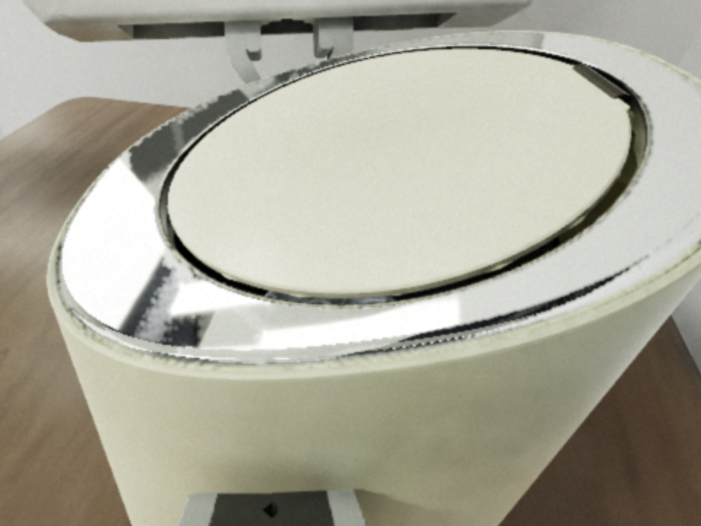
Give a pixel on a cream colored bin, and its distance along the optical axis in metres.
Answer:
[414, 442], 0.074 metres

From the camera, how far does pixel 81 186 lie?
35.1 centimetres

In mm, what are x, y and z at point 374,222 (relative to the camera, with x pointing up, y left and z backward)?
(8, -4, -80)

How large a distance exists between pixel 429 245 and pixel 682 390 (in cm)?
26.2

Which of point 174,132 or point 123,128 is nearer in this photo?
point 174,132

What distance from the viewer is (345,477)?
0.265 feet

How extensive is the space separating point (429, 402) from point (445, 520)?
0.048m

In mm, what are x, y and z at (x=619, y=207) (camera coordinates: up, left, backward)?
(9, -39, -72)

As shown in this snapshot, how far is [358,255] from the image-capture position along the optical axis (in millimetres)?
74

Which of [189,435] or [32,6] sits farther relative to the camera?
[32,6]

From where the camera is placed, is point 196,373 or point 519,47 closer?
point 196,373

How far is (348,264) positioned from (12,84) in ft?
2.187

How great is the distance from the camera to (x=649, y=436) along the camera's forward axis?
0.817 feet

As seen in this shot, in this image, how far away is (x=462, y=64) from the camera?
121 mm

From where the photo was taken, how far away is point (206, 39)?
0.426 metres

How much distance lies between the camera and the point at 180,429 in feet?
0.247

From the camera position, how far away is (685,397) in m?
0.267

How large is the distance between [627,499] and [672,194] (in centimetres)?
20.3
